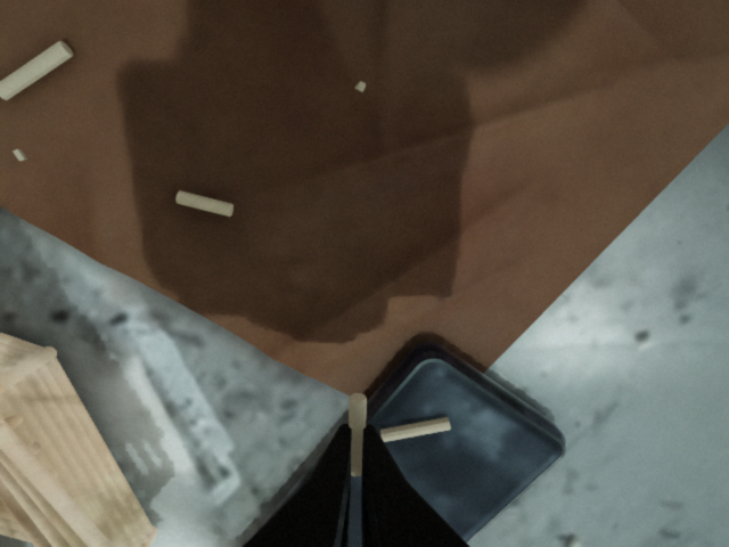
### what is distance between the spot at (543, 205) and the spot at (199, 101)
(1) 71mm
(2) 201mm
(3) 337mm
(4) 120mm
(4) 120mm

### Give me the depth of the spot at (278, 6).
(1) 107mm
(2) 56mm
(1) 107mm

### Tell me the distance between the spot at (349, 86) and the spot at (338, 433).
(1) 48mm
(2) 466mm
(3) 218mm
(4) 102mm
(4) 102mm

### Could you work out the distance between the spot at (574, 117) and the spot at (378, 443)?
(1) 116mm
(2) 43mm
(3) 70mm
(1) 116mm

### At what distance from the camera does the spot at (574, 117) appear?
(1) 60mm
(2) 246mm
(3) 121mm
(3) 121mm

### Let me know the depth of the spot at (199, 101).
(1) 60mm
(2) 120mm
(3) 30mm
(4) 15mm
(2) 120mm

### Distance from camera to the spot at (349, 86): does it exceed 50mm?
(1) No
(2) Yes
(2) Yes

